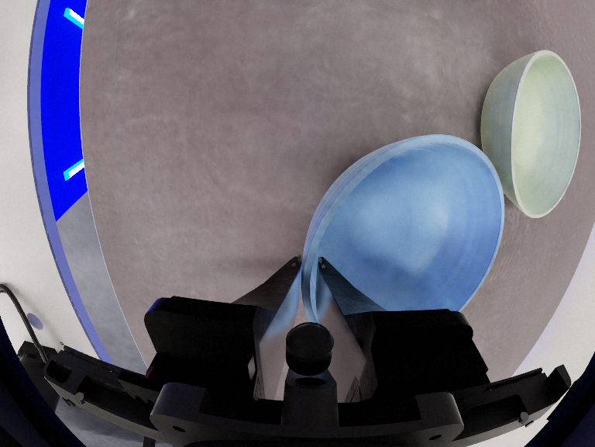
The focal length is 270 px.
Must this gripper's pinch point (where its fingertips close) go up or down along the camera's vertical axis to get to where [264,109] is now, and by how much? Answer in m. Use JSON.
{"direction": "up", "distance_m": 0.088}

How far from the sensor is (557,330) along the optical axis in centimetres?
39.2

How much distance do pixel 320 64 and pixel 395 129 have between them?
6.7cm

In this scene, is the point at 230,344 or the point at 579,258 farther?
the point at 579,258

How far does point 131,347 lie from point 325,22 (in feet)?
5.06

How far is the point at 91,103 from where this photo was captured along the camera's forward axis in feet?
0.40

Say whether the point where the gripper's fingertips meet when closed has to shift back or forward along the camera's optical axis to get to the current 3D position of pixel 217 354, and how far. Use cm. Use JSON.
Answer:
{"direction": "back", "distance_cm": 7.7}

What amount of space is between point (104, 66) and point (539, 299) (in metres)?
0.65

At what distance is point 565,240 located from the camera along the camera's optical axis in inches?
11.40

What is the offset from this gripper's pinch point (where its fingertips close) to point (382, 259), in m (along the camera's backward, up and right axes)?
(-0.052, -0.005, 0.056)

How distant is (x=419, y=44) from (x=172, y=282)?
24.7 centimetres

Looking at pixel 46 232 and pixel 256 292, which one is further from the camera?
pixel 46 232

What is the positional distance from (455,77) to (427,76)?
0.03 metres

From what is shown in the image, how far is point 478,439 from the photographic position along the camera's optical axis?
0.150 ft

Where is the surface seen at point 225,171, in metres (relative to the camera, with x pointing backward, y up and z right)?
(-0.158, 0.031, -0.044)

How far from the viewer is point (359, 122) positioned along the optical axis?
0.16m

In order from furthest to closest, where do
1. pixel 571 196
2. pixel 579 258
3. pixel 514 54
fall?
pixel 579 258 → pixel 571 196 → pixel 514 54

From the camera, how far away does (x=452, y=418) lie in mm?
31

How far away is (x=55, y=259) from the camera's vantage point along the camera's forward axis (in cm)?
15.2

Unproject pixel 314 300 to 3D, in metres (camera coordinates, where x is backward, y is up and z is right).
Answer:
(-0.139, -0.041, 0.009)

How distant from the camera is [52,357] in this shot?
0.183 ft

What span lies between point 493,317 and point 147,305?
42.7 cm

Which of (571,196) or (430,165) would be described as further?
(571,196)

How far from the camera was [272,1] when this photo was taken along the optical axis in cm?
12.0

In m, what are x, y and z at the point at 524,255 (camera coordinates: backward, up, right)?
(-0.264, -0.043, 0.301)

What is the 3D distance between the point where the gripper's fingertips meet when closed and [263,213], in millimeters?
55

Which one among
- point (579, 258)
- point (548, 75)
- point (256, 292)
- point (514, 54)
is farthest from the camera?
point (579, 258)
